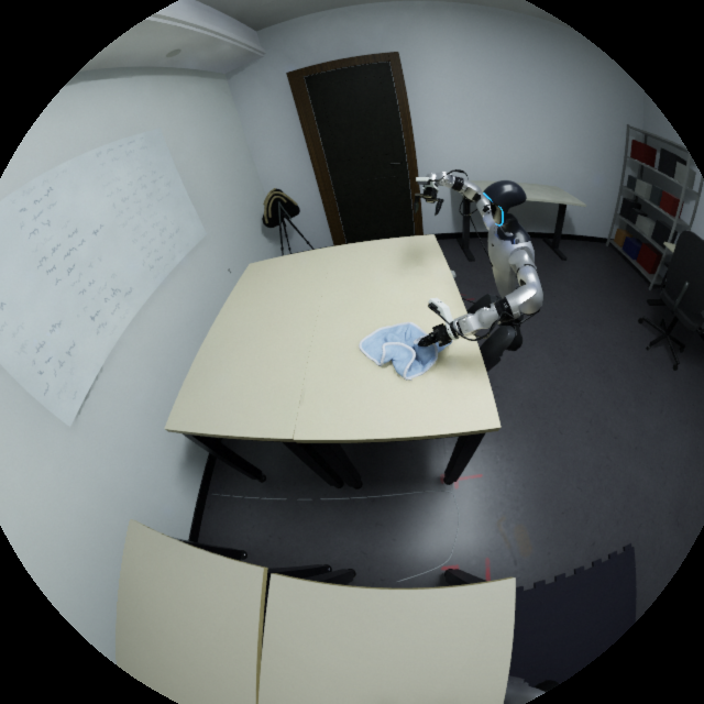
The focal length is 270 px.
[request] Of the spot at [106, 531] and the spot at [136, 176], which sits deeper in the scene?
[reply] the spot at [136, 176]
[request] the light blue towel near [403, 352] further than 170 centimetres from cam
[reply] no
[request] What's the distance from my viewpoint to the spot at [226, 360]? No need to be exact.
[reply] 105 centimetres
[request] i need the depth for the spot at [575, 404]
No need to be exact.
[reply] 131 centimetres
